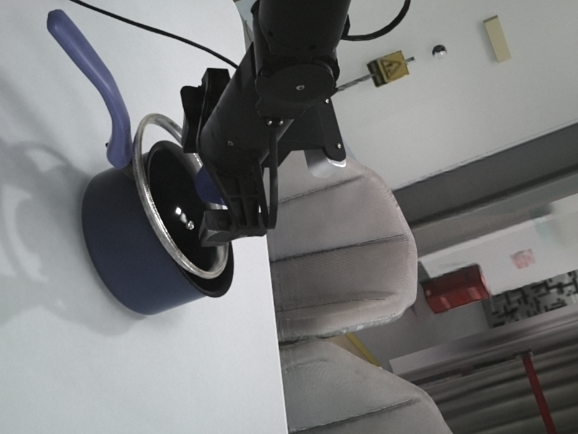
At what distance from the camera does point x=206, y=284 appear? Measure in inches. 32.4 in
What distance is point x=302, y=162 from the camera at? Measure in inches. 63.2 in
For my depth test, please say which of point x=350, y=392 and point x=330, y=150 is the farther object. Point x=350, y=392
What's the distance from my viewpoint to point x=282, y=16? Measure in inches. 18.9 in
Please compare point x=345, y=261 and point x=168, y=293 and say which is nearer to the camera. Point x=168, y=293
